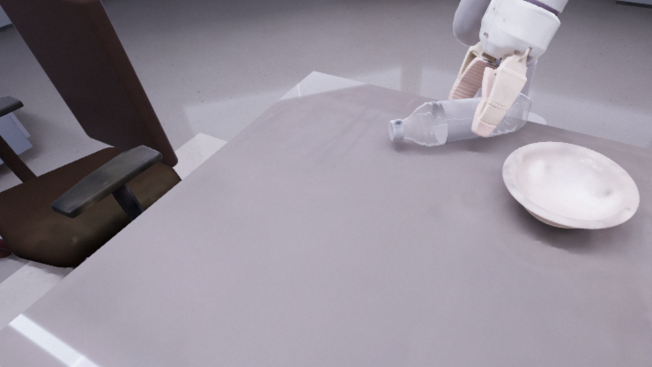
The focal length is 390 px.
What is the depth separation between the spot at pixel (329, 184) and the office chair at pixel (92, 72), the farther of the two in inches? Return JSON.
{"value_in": 24.8}
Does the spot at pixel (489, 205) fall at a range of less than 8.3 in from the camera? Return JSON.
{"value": false}
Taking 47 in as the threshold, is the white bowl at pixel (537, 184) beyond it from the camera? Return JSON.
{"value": false}
